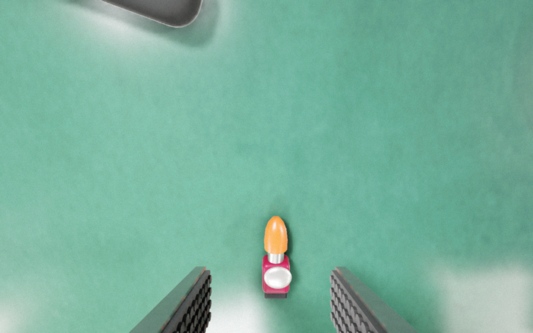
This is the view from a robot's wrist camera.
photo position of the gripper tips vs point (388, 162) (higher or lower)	lower
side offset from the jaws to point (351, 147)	right by 2 inches
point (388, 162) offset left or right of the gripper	right by 3 inches
